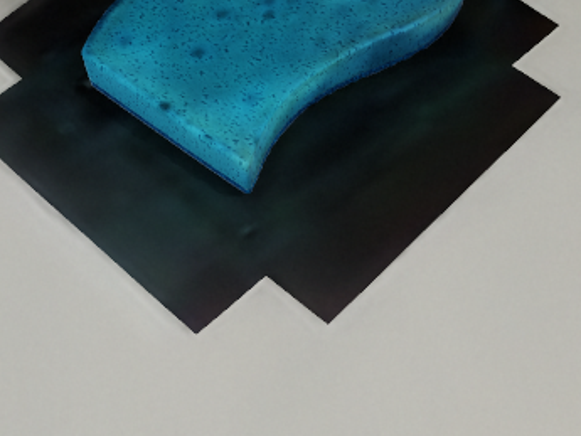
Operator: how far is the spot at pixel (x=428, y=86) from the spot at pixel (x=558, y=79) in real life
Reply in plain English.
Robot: The distance from the spot at pixel (x=558, y=79) to the spot at pixel (x=428, y=86) is 3.9 centimeters.
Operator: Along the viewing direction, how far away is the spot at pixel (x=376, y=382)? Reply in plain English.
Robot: Along the camera's viewing axis, the spot at pixel (x=376, y=382) is 27.6 centimeters out.
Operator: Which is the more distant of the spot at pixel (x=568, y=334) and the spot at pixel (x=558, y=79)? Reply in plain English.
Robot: Checking the spot at pixel (x=568, y=334) against the spot at pixel (x=558, y=79), the farther from the camera turns out to be the spot at pixel (x=558, y=79).
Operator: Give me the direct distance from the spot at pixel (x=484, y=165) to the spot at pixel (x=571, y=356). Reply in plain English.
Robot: The real-world distance between the spot at pixel (x=484, y=165) and the spot at pixel (x=571, y=356) is approximately 6.2 centimeters.
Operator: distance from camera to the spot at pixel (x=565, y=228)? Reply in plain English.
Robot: The spot at pixel (x=565, y=228) sits 30.0 centimeters from the camera.
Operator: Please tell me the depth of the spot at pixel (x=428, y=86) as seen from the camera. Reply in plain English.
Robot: Along the camera's viewing axis, the spot at pixel (x=428, y=86) is 32.5 centimeters out.
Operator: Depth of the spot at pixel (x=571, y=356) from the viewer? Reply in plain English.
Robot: From the look of it, the spot at pixel (x=571, y=356) is 28.0 centimeters from the camera.
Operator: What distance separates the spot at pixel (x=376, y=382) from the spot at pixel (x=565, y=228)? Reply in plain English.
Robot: distance from the spot at pixel (x=376, y=382) to the spot at pixel (x=565, y=228) is roughly 7.2 centimeters
